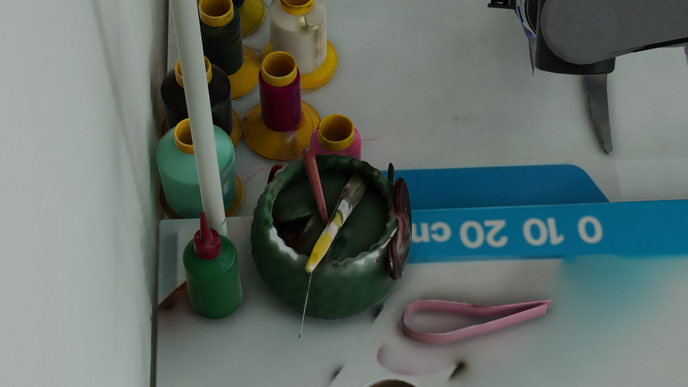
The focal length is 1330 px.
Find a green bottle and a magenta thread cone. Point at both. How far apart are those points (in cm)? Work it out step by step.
Green bottle: pixel (211, 298), depth ≈ 103.7 cm
Magenta thread cone: pixel (286, 122), depth ≈ 116.1 cm
Difference across the image ≈ 15.9 cm
Depth difference = 116.1 − 103.7 = 12.4 cm
Total distance = √(difference across the image² + depth difference²) = √(15.9² + 12.4²) = 20.2 cm
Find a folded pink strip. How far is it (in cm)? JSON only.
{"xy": [538, 310], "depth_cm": 107.0}
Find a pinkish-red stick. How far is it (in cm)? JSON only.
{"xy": [319, 200], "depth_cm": 104.3}
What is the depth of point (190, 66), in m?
0.853
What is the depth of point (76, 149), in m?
0.744
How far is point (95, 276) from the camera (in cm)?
79.5
